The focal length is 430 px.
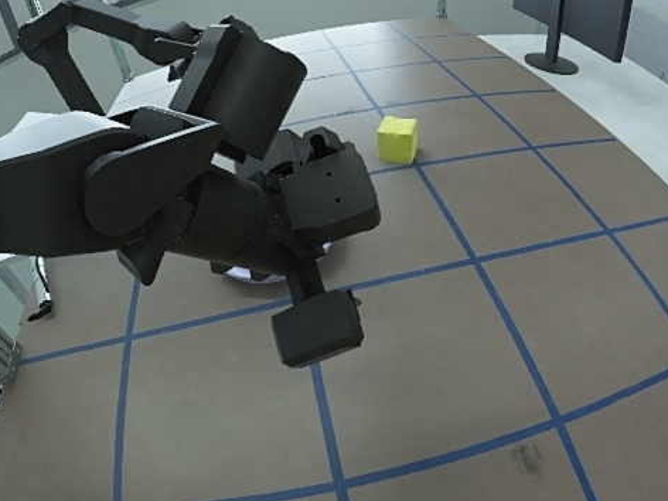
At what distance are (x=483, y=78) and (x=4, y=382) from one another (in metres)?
1.187

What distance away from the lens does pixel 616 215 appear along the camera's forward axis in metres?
0.594

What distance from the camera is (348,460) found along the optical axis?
1.276 feet

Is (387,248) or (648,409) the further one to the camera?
(387,248)

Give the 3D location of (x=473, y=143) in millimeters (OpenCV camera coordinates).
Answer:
(262, -206, 766)

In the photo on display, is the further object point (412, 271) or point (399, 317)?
point (412, 271)

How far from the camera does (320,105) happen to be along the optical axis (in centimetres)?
94.1

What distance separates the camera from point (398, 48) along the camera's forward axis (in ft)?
3.891

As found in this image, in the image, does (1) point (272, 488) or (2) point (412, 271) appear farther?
(2) point (412, 271)

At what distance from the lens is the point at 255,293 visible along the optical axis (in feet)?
1.841

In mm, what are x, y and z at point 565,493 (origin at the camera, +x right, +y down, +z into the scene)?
(230, 233, 329)

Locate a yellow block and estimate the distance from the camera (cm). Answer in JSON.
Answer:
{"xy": [391, 136], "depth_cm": 70.5}

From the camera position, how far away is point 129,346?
521mm

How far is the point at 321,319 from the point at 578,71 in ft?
4.764

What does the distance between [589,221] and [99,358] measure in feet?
2.468

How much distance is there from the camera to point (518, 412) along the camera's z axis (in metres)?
0.400

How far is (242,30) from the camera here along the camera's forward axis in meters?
0.546

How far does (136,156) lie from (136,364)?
0.422 metres
